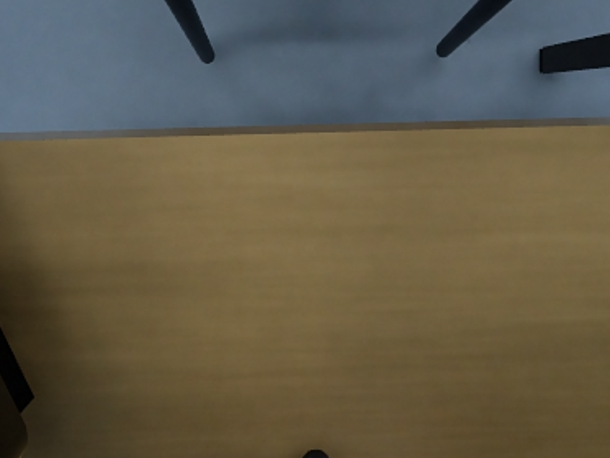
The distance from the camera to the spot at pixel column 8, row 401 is seven centimetres.
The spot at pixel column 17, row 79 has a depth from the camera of seventy-seven centimetres.
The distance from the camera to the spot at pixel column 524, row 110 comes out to eighty centimetres.
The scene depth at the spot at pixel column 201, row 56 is seventy-one centimetres.
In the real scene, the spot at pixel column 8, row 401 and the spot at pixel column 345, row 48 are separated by seventy-eight centimetres, point to point.
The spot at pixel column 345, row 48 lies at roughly seventy-six centimetres from the camera.
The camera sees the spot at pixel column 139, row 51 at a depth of seventy-six centimetres.
